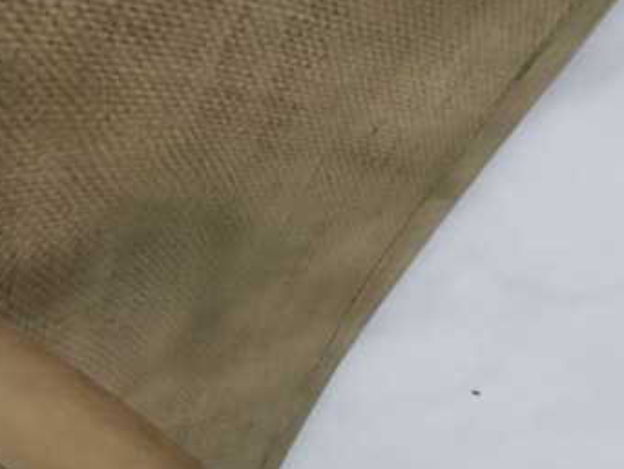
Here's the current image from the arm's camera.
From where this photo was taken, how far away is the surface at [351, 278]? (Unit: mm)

The z-distance from the camera to the surface at [351, 278] is 289 millimeters.

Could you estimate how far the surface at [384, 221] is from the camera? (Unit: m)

The surface at [384, 221] lies at roughly 0.269 meters from the camera.

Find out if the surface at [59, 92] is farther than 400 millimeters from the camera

No

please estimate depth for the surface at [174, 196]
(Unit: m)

Looking through the camera, the surface at [174, 196] is about 0.204 meters away.

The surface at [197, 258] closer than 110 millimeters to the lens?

No

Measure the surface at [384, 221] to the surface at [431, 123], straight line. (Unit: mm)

The direct distance between the surface at [384, 221] and the surface at [431, 123] works out to 48 millimeters.

